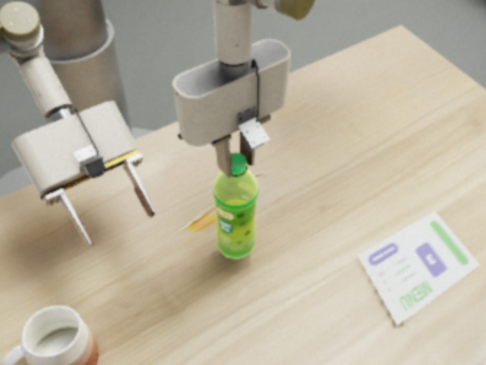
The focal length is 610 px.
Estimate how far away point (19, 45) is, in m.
0.857
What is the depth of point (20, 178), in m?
1.567
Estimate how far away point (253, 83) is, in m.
0.734
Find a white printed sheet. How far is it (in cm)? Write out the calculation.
Location: (412, 262)
Edge pixels: (400, 230), (438, 295)
Size in the image = sqrt((438 - 400)^2 + (295 - 230)^2) = 75 px
Physical size: about 13.4 cm
Distance from the camera = focal length * physical size / size in the image = 610 * 13.4 / 75 = 109.0 cm
